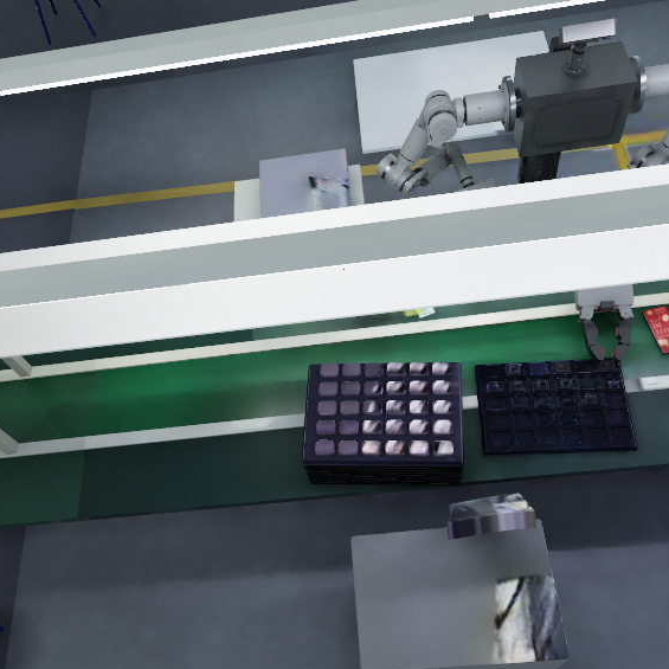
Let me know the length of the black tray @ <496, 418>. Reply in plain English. 0.47 meters.
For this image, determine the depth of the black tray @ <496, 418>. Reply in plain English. The depth is 2.35 meters.
